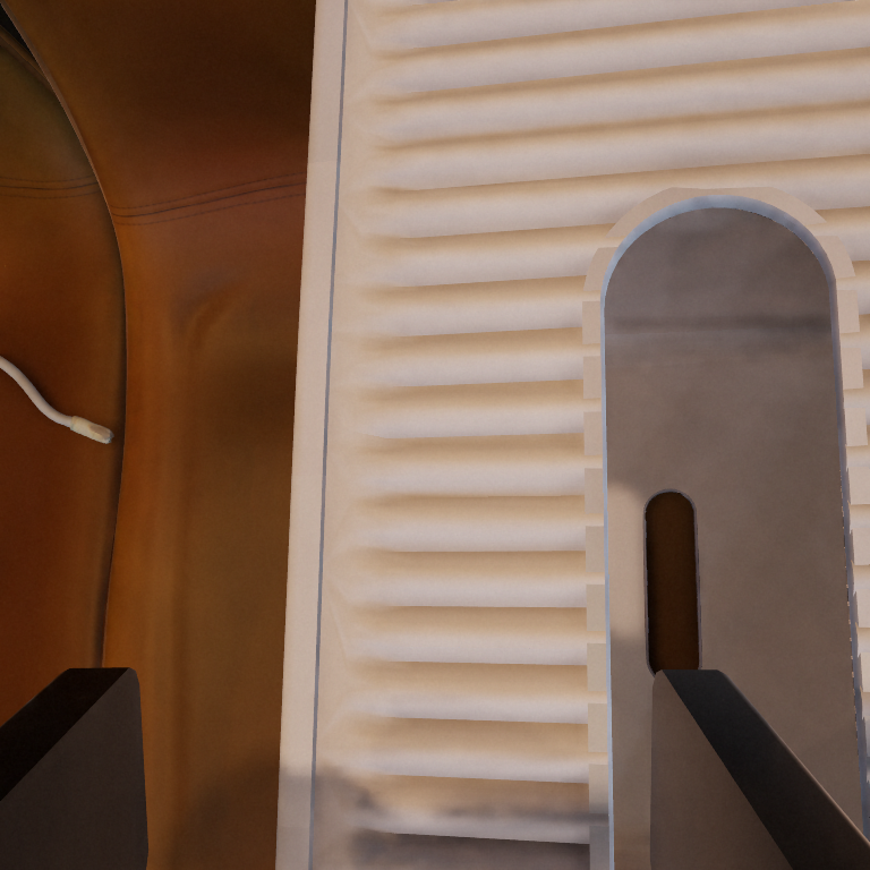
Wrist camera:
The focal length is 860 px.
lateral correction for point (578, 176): right
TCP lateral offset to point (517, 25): 0.6 inches to the right
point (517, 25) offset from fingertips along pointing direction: 1.5 inches
